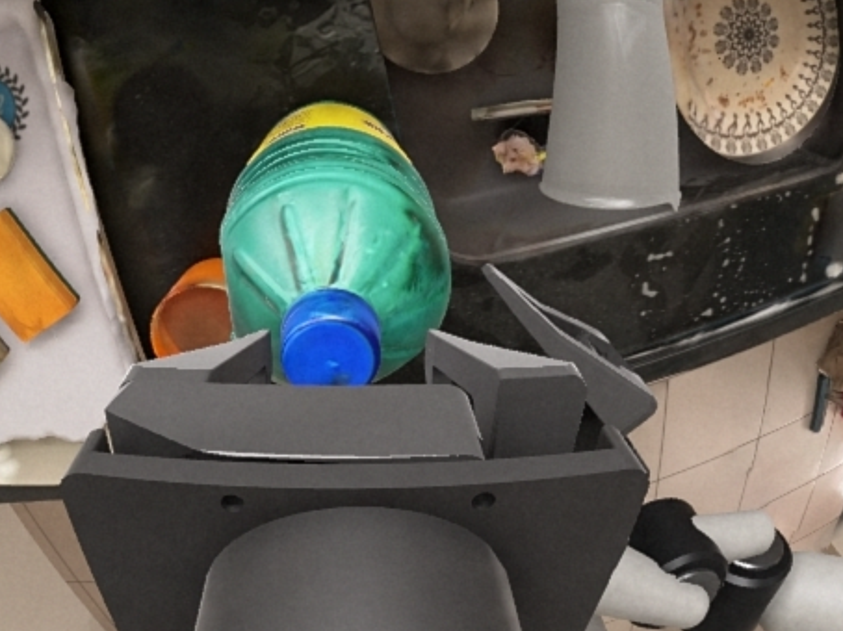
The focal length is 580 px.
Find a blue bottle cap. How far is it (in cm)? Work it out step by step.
Location: (324, 336)
Edge pixels: (280, 336), (380, 336)
Apparent span = 380 − 280 = 100 px
Real span ≈ 3.2 cm
Depth = focal length × real span / apparent span = 580 × 3.2 / 100 = 18.6 cm
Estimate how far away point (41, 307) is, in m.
0.449
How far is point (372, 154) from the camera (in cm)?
26.3
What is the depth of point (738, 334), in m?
0.496
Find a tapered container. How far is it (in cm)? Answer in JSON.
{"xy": [609, 82], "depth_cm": 45.2}
